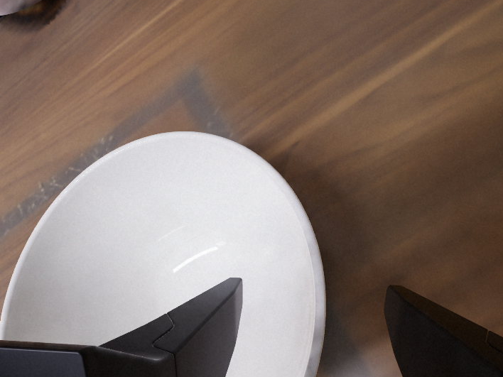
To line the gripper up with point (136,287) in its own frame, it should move 91mm left and 31mm down.
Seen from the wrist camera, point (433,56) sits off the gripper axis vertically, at 88mm up.
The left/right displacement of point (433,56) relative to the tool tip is 66mm right.
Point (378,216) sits 73mm from the gripper's fingertips.
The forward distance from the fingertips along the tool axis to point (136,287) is 57mm.
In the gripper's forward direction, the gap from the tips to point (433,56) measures 107mm.
